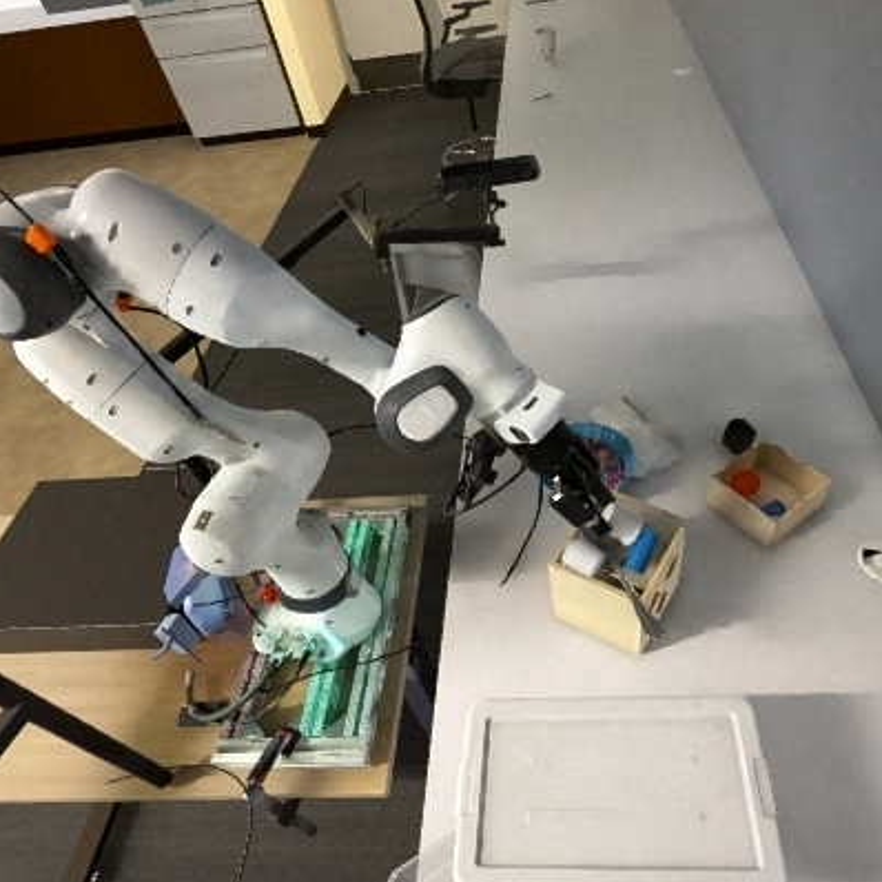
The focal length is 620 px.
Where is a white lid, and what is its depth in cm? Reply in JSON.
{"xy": [683, 774], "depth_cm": 67.2}
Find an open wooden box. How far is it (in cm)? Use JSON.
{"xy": [781, 473], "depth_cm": 105.3}
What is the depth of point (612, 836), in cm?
64.2
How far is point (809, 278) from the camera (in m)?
1.396
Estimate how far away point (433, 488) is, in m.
2.590
